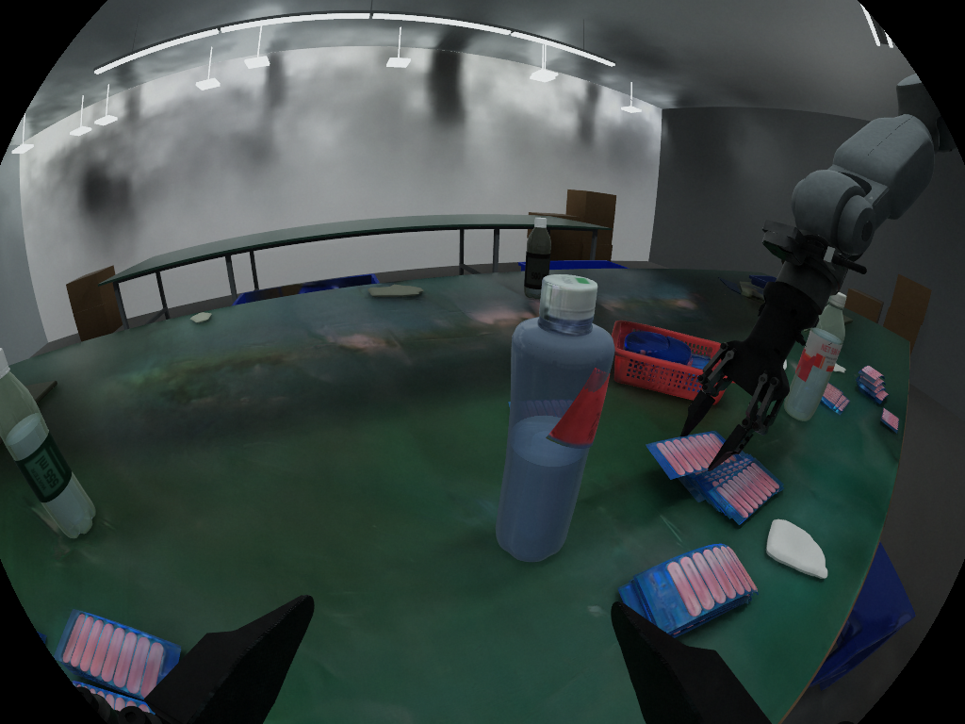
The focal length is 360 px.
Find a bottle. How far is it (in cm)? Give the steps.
Pixel: (538, 250)
Edge pixels: (535, 298), (540, 225)
Size in the image = sqrt((540 - 535)^2 + (298 - 225)^2) = 73 px
True size ≈ 19.3 cm
Distance = focal length * true size / size in the image = 360 * 19.3 / 73 = 95.2 cm
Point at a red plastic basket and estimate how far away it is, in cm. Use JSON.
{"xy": [621, 360], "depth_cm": 53.1}
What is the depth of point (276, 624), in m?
0.061
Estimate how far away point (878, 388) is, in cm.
48.0
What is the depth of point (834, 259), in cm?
18.7
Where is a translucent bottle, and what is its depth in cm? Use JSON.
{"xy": [546, 457], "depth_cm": 21.6}
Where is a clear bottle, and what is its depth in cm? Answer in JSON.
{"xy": [811, 375], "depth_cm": 41.0}
